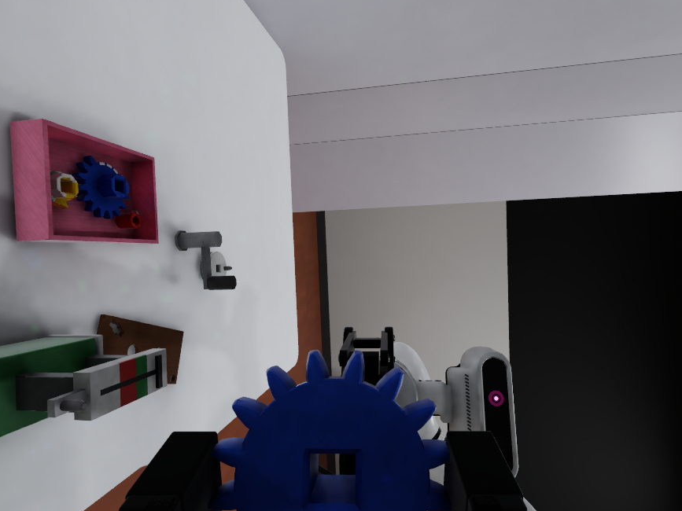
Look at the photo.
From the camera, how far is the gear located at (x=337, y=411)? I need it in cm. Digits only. 8
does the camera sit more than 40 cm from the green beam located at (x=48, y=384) No.
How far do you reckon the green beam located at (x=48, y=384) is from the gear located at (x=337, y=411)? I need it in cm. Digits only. 20
